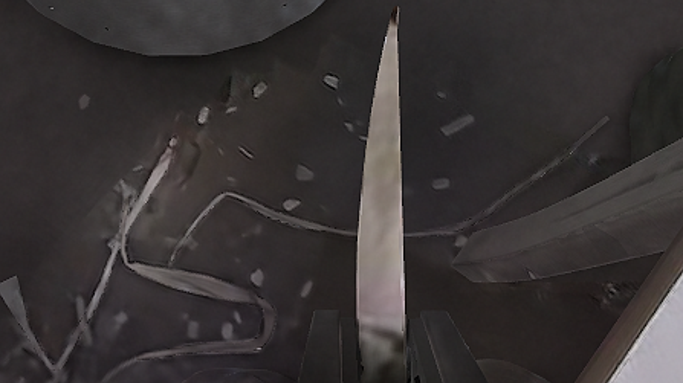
the short strip at 16,301 distance to camera (mm) ... 946
farther from lens, the long thin strip at 514,189 or the spot at 313,337 ... long thin strip at 514,189
estimated depth of the spot at 391,199 (mm) ... 130
depth to the spot at 225,34 (mm) ... 897
depth of the grey strip at 162,276 (mm) ... 955
the short strip at 16,301 distance from the grey strip at 162,276 (mm) ... 167
straight-line distance the long thin strip at 514,189 to the spot at 313,337 (mm) ... 893
viewer distance to the spot at 378,127 (mm) ... 133
